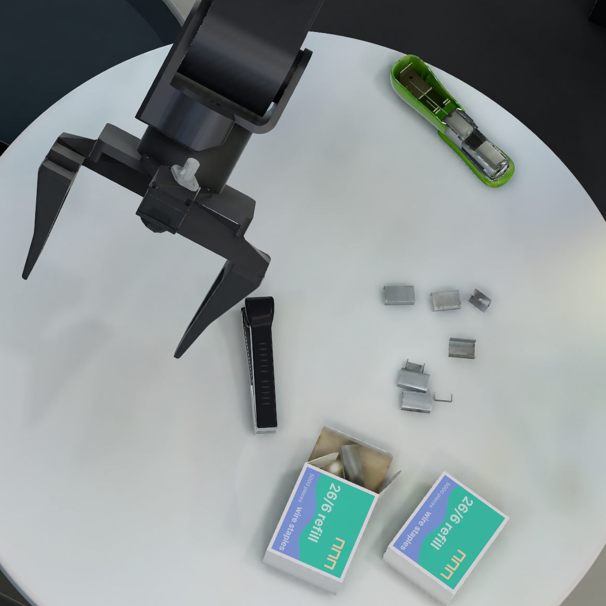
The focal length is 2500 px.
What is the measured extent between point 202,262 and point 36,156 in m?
0.138

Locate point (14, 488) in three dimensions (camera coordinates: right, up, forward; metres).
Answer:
(-0.191, -0.123, 1.659)

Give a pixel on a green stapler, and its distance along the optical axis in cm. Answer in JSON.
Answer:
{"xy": [429, 91], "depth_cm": 179.3}

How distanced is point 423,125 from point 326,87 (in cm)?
7.5

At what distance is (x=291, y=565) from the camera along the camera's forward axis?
163.5cm

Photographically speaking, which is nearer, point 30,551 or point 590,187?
point 30,551

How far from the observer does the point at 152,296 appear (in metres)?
1.718

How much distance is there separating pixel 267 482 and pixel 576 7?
646 mm

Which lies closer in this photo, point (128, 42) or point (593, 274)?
point (593, 274)

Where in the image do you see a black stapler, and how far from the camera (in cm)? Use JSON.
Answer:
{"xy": [260, 313], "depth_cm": 168.0}

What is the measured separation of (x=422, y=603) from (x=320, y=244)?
0.263 m

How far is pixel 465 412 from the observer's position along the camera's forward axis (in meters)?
1.712

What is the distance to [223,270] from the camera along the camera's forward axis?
4.996ft

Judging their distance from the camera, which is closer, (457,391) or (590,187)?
(457,391)

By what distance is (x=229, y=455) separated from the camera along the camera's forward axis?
1683mm

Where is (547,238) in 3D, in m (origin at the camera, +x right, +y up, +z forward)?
(0.172, 0.046, 1.766)

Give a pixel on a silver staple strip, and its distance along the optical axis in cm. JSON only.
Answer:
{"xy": [417, 403], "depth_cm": 170.4}

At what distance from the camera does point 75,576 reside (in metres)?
1.642

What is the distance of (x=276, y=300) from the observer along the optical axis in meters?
1.727

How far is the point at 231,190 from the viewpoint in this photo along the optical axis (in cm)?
151.5

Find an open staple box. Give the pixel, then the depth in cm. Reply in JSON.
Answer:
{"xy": [318, 513], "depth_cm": 164.0}

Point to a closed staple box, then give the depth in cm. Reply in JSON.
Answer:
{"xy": [449, 515], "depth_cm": 164.9}
